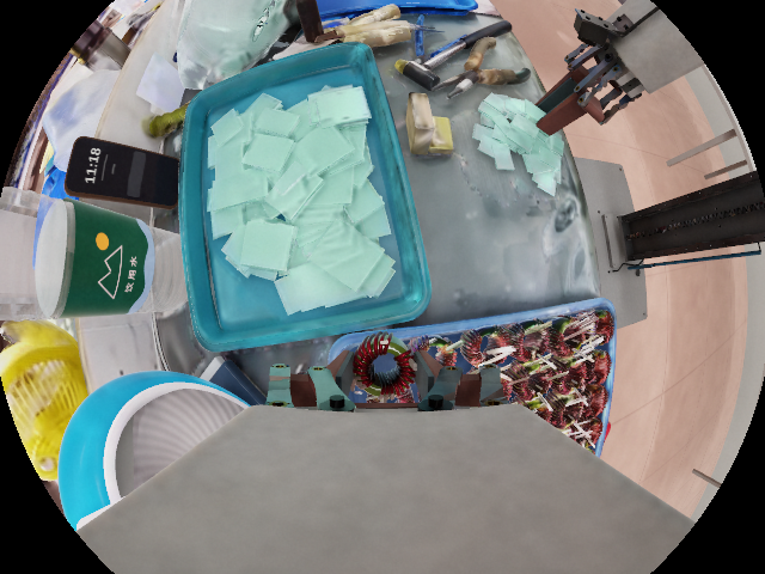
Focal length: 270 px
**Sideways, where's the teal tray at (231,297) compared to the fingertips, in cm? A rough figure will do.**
17 cm left.

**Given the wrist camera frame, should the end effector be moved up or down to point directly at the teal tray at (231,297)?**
Up.

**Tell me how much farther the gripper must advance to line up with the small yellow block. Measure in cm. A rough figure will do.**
~8 cm.

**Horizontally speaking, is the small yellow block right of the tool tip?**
Yes.

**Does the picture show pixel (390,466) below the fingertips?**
Yes.

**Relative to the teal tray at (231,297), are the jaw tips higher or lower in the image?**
Lower.

